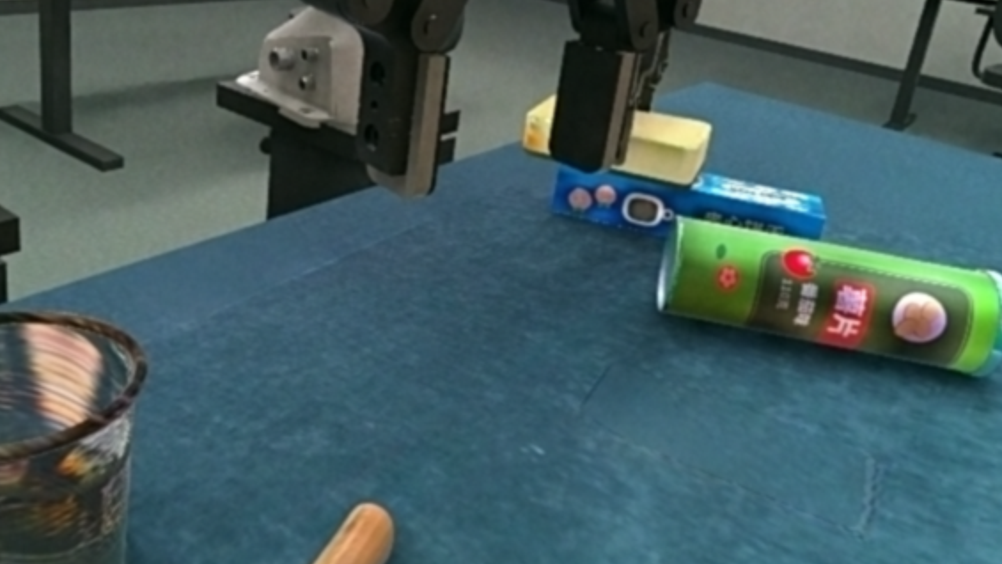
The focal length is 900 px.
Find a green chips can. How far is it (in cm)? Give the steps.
Position in the image: (728, 261)
Opposite edges: (820, 341), (839, 246)
Apparent size = √((839 - 820)² + (341 - 246)²) = 97 px
Real size ≈ 6.5 cm
Distance = focal length × real size / apparent size = 900 × 6.5 / 97 = 60.3 cm
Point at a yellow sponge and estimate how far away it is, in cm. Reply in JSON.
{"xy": [664, 162], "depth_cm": 56.1}
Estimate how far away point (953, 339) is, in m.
0.581
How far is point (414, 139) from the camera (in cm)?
22.4
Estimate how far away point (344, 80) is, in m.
0.882
